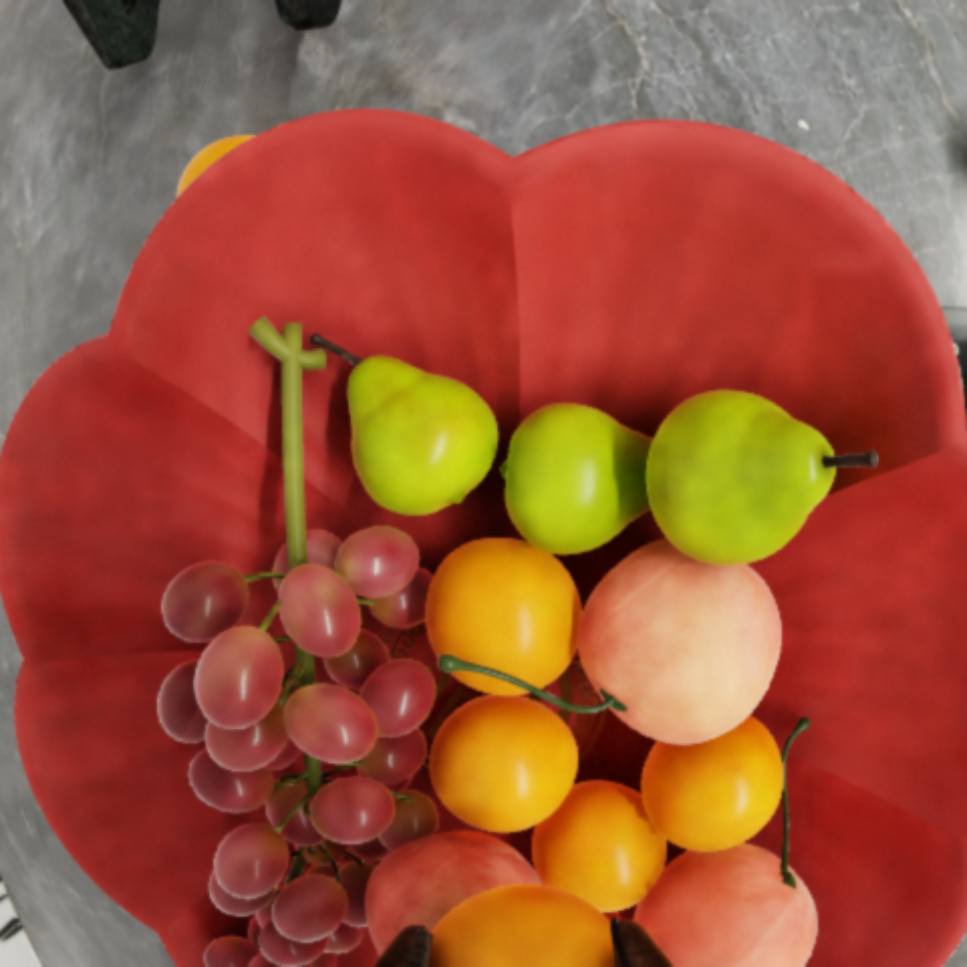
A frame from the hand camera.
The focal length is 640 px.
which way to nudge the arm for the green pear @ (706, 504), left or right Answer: Right.
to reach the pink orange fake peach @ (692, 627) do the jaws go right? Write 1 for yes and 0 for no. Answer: 1
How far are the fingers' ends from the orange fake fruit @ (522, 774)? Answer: Roughly 4.6cm.
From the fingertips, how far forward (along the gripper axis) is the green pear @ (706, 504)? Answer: Roughly 3.4cm.
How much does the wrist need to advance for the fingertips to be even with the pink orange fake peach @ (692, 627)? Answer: Roughly 3.6cm.
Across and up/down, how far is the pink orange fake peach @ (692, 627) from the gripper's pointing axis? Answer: Right: 3.0cm, then up: 4.2cm.
